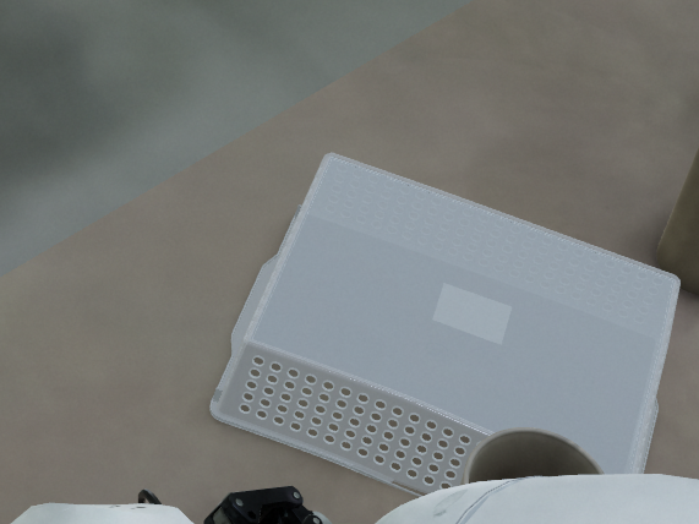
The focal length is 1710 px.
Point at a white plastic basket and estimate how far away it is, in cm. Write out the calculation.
Pixel: (392, 328)
Opposite edges: (256, 280), (654, 424)
Size in pixels = sqrt((654 - 256)^2 + (424 - 280)^2) = 423 px
Physical size ≈ 27.9 cm
Distance from the camera = focal length * physical size / size in pixels = 1710 * 27.9 / 423 = 112.8 cm
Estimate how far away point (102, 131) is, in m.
2.537
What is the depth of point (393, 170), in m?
1.330
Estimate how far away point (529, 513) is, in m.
0.523
